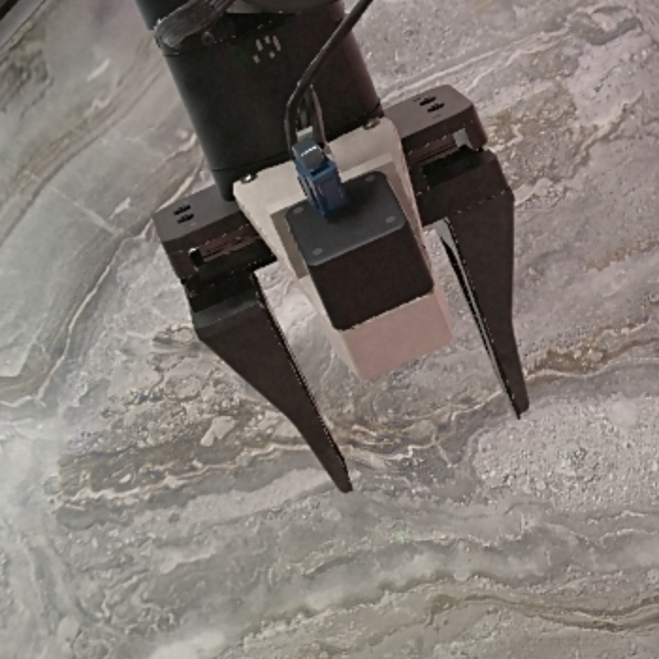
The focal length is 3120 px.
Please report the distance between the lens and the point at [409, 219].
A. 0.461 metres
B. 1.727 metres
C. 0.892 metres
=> C. 0.892 metres
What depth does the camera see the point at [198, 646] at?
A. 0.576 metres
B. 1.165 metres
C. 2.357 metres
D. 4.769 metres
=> B. 1.165 metres
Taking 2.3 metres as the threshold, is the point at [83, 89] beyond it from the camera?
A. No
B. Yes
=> A. No
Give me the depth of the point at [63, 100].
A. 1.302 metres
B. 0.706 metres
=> A. 1.302 metres
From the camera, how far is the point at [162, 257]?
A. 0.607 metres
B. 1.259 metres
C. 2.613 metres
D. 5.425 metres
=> B. 1.259 metres
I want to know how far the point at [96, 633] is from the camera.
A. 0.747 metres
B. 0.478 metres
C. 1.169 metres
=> C. 1.169 metres
